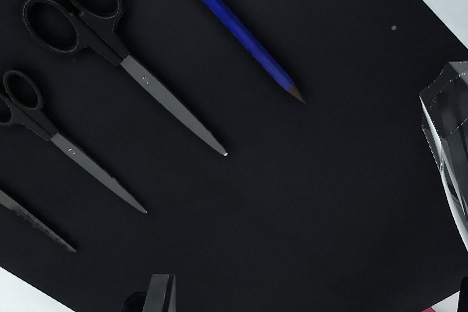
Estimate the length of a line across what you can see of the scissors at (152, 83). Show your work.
Real span ≈ 13.1 cm
Edge pixels: (76, 10), (226, 155)
Span in pixels = √((226 − 76)² + (155 − 10)²) = 209 px
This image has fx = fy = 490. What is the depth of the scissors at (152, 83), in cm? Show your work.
Distance = focal length × real span / span in pixels = 490 × 13.1 / 209 = 30.7 cm
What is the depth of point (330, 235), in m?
0.36
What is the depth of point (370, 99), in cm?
30.4
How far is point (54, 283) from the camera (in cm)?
42.5
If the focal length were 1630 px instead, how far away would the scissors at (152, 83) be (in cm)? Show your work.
Distance = focal length × real span / span in pixels = 1630 × 13.1 / 209 = 102.2 cm
